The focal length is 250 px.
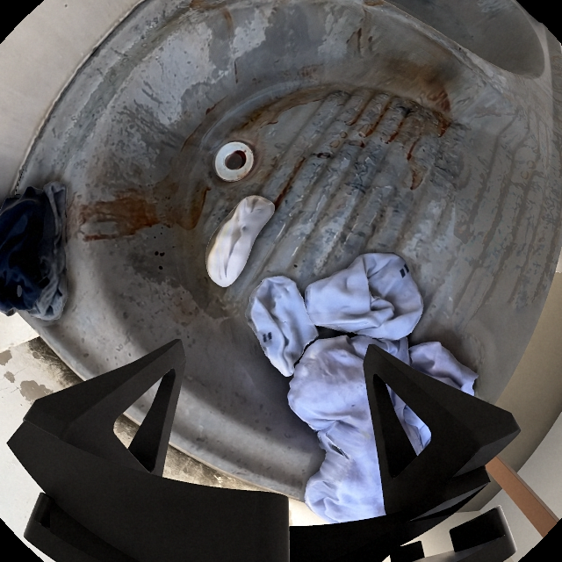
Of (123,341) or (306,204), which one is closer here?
(123,341)

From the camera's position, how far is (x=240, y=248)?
29.6 centimetres

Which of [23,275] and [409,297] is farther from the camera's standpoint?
[409,297]

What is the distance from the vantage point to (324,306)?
0.886 ft

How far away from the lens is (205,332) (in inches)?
11.39

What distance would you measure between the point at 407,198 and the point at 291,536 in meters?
0.32

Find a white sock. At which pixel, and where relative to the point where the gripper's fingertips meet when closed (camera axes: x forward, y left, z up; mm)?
(226, 244), offset (177, 62, 78)

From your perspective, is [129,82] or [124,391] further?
[129,82]

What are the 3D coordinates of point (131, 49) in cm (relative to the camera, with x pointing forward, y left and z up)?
(17.1, 17.7, 27.3)

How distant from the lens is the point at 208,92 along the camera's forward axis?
11.33 inches

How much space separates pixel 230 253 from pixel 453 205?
0.924 feet

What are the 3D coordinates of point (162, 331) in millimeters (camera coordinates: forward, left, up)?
(250, 128, -55)

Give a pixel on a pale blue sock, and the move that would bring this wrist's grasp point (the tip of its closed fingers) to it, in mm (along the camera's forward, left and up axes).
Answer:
(375, 279), offset (153, -108, 36)

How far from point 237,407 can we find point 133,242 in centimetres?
22.2

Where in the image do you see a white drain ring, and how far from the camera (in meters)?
(226, 148), 0.345 meters

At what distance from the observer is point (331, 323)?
0.26 m

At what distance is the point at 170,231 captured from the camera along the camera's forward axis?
327 millimetres

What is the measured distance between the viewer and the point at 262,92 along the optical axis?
0.32 metres

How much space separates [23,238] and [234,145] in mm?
309

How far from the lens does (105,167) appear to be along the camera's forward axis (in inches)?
8.68
